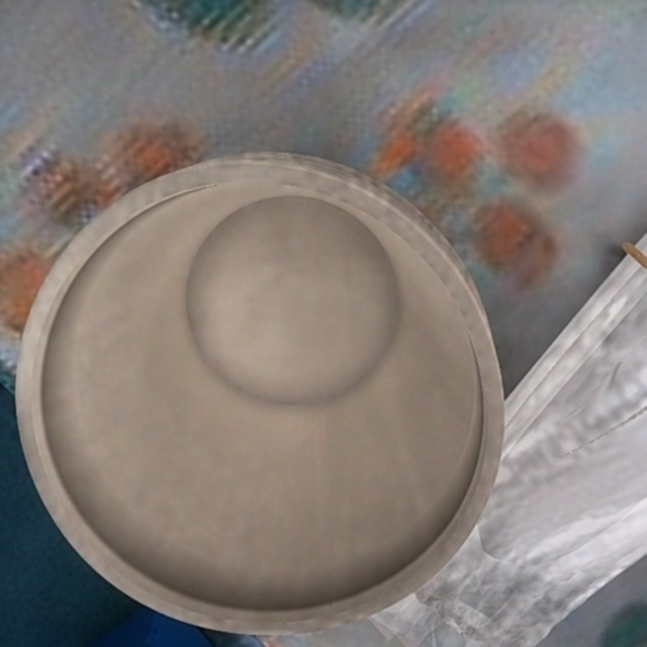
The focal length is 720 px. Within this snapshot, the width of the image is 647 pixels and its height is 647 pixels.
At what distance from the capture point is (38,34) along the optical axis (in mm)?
184

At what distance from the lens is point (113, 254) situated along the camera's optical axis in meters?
0.12

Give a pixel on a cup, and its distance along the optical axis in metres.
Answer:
(170,433), 0.152 metres

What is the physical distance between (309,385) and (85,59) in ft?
0.33

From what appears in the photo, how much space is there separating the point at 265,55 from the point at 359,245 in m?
0.06

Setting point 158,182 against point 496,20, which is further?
point 496,20

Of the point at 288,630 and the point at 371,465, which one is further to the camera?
the point at 371,465

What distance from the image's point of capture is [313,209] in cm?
17.9

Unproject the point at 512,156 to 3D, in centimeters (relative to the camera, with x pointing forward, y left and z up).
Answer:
(19.4, -5.0, 4.5)

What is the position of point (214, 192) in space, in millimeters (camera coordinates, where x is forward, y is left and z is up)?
(123, 18, 22)

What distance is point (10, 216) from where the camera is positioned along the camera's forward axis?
0.615 feet

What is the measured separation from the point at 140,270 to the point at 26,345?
36mm

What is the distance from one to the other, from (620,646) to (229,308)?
0.540 feet

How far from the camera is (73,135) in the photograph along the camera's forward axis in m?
0.19

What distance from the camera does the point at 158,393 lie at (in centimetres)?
15.6

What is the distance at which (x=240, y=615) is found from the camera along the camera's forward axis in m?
0.12

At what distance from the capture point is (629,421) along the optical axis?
169 mm

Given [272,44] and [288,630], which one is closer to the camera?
[288,630]
